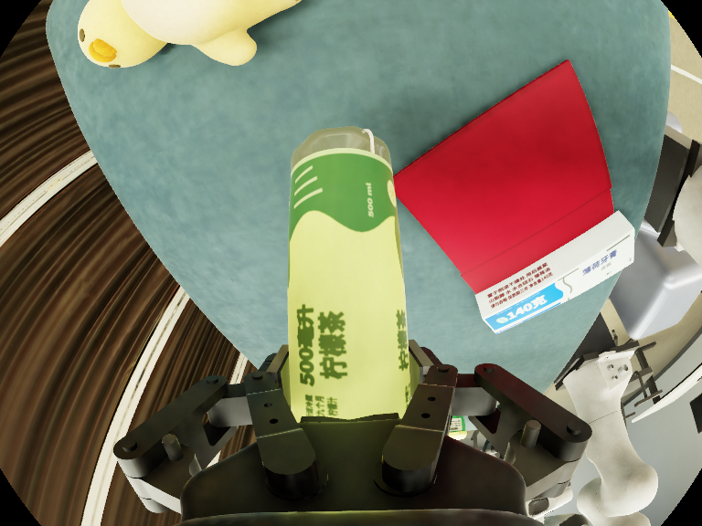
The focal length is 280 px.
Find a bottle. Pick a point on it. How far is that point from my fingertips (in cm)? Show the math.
Where the fingertips would meet: pixel (349, 360), depth ~ 14.6 cm
Bottle: pixel (362, 303), depth ~ 11.2 cm
Ahead = object depth - fingertip depth = 11.2 - 14.6 = -3.4 cm
Right of the fingertips ~ 0.5 cm
Down from the fingertips ~ -3.7 cm
Total distance = sqrt(ahead**2 + right**2 + down**2) = sqrt((-3.4)**2 + 0.5**2 + (-3.7)**2) = 5.0 cm
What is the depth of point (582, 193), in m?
0.23
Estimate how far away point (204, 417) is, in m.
0.91
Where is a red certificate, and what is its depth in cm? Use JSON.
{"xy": [547, 145], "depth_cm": 20.2}
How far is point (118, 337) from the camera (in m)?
0.58
